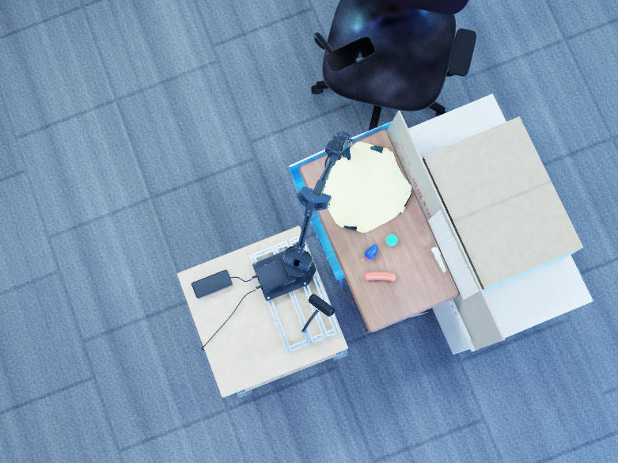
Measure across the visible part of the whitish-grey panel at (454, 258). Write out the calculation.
True size ≈ 30.5 cm
Edge pixels: (434, 214), (471, 295)
Size in pixels = sqrt((471 - 434)^2 + (295 - 214)^2) = 89 px
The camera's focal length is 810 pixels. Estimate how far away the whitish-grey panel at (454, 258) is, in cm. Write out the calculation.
Distance from the camera = focal length * true size / size in pixels = 810 * 30.5 / 89 = 277.6 cm
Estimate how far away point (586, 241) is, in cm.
349.1
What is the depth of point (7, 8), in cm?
383.2
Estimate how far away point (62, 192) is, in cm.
366.2
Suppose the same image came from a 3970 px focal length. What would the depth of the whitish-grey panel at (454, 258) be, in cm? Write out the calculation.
Distance from the camera = focal length * true size / size in pixels = 3970 * 30.5 / 89 = 1360.5 cm
